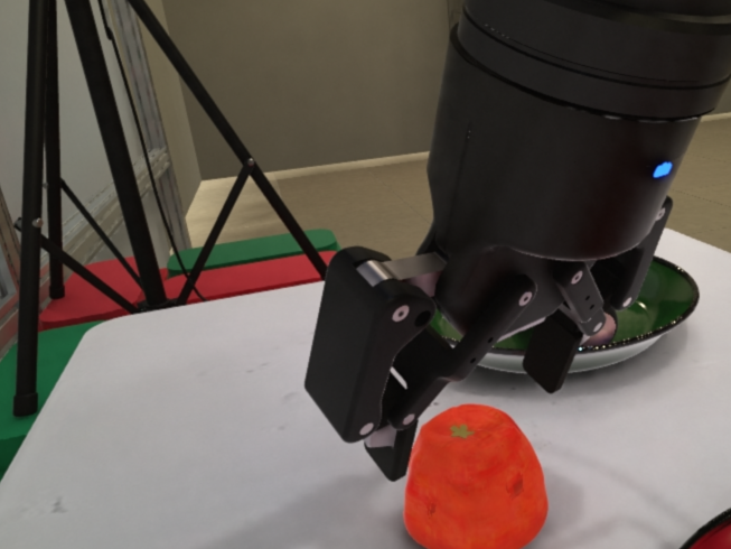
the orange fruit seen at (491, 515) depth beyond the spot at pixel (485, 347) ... 6 centimeters
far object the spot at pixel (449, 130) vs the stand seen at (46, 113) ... the stand seen at (46, 113)
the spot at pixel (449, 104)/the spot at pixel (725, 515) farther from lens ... the spot at pixel (725, 515)
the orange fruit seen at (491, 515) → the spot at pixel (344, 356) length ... 12 centimeters
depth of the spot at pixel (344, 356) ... 19 centimeters
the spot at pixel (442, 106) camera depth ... 18 centimeters
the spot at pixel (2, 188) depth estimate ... 117 centimeters
